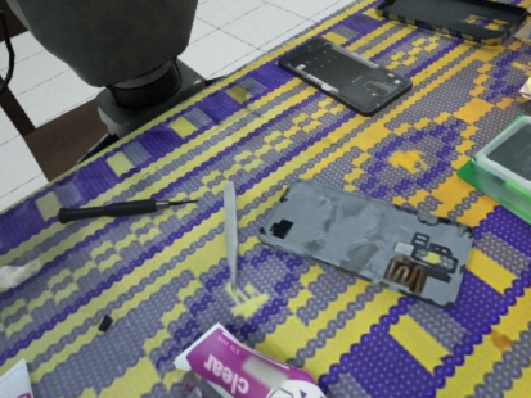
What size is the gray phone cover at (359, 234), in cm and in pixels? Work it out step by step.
Real span ≈ 16.1 cm
Endpoints: (275, 206), (464, 269)
Apparent span = √((464 − 275)² + (269 − 206)²) = 199 px
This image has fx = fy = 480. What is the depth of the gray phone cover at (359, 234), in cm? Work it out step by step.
Depth = focal length × real span ÷ apparent span = 480 × 16.1 ÷ 199 = 38.8 cm
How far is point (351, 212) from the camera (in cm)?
40.7
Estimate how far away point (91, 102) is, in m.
1.185
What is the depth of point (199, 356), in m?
0.322
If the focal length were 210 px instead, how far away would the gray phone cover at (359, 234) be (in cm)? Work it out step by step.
Depth = focal length × real span ÷ apparent span = 210 × 16.1 ÷ 199 = 17.0 cm
